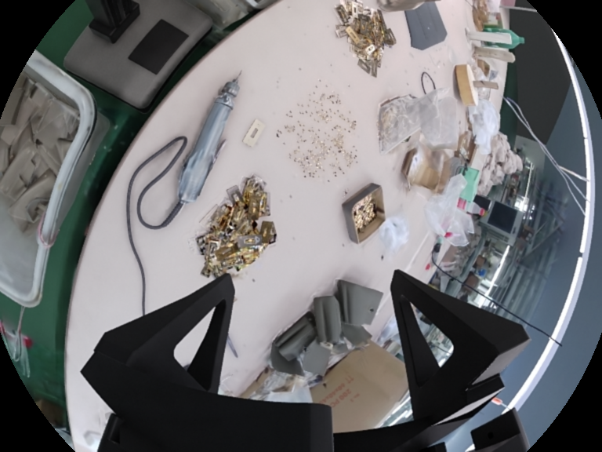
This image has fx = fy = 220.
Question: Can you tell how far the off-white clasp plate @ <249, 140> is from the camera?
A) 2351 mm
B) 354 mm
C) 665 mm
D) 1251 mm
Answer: B

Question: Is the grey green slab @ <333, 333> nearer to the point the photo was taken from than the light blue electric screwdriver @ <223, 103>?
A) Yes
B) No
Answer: B

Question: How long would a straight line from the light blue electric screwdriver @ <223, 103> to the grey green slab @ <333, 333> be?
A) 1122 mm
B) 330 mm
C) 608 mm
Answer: C

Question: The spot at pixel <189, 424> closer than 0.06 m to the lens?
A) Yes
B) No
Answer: A

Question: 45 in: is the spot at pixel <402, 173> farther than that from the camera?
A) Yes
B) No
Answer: B

